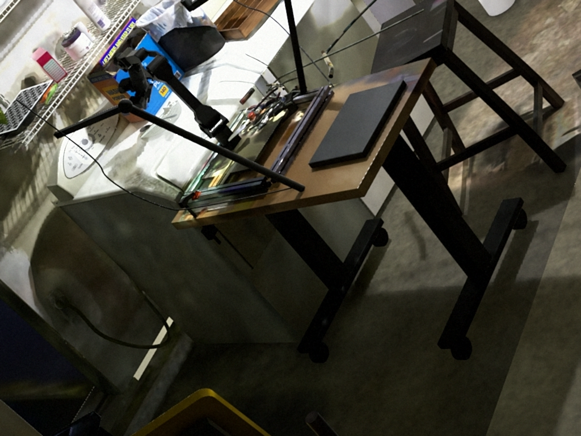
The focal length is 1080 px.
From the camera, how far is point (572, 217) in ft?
12.659

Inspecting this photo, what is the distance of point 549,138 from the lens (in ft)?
14.091

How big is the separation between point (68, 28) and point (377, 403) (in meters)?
2.215

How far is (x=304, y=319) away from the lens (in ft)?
14.065

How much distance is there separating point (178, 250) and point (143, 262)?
28.8cm

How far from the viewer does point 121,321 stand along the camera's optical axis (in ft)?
15.654

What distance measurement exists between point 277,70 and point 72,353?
4.889 ft

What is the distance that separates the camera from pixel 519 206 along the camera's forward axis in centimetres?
392.5

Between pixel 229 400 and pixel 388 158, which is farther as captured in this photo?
pixel 229 400

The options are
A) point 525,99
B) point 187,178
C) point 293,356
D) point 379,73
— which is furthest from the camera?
point 525,99

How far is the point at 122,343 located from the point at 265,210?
1.435 metres

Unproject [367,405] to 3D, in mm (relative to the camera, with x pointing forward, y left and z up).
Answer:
(3811, -273, -662)

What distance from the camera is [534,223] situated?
3.968 metres

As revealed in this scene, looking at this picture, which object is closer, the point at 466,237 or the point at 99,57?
the point at 466,237

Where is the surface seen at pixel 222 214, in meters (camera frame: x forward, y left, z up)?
(3.670, 0.230, 0.011)

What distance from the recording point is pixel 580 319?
3471 millimetres

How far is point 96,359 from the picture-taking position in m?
4.647
